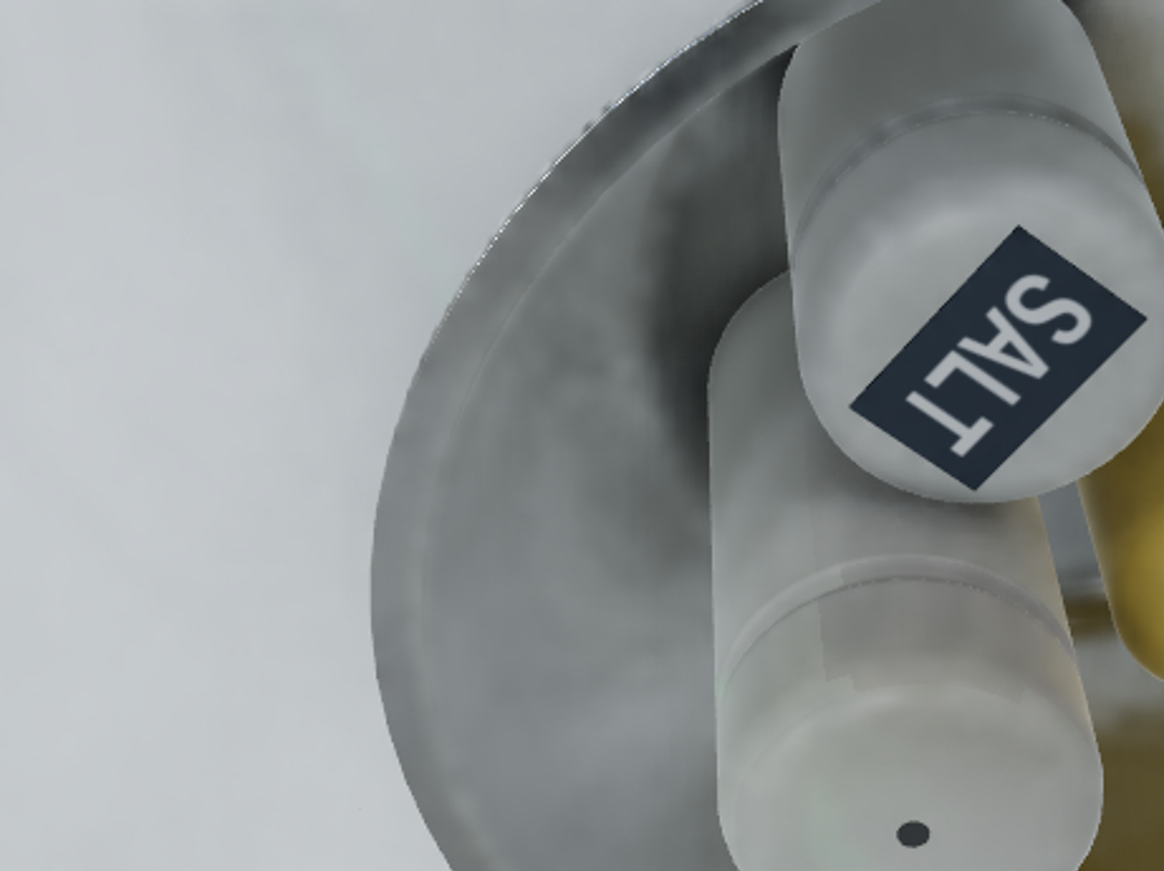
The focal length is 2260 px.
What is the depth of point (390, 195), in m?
0.276
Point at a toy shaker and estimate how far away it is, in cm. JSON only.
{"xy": [1016, 324], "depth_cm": 21.1}
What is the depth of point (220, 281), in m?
0.285
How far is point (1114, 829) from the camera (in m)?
0.281
